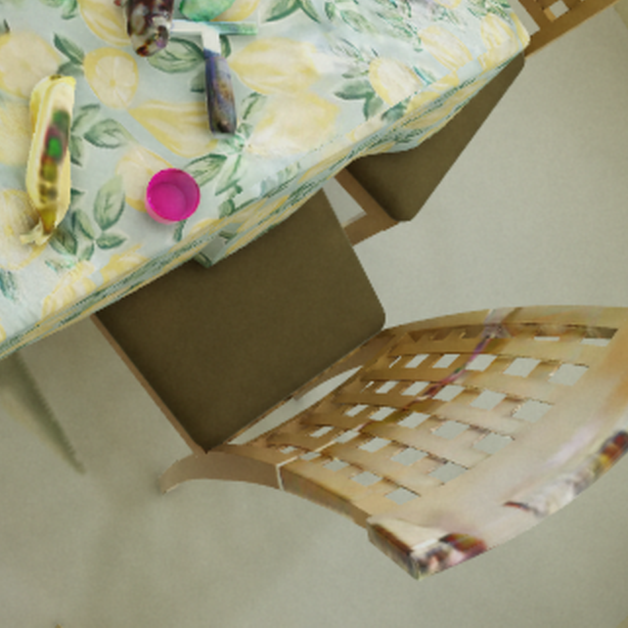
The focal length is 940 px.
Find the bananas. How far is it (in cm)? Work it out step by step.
Location: (57, 106)
Endpoints: (43, 242), (55, 74)
Size in pixels = √((55 - 43)² + (242 - 74)²) = 168 px
Real size ≈ 17.9 cm
Depth = focal length × real size / size in pixels = 940 × 17.9 / 168 = 100.2 cm
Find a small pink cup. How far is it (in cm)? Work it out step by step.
Location: (165, 198)
Endpoints: (151, 217), (191, 177)
Size in pixels = √((191 - 151)² + (217 - 177)²) = 57 px
Real size ≈ 6.1 cm
Depth = focal length × real size / size in pixels = 940 × 6.1 / 57 = 100.6 cm
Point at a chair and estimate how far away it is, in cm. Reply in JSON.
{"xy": [298, 335], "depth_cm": 133.1}
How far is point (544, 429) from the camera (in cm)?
91.2
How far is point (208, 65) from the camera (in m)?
1.037
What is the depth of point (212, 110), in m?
1.024
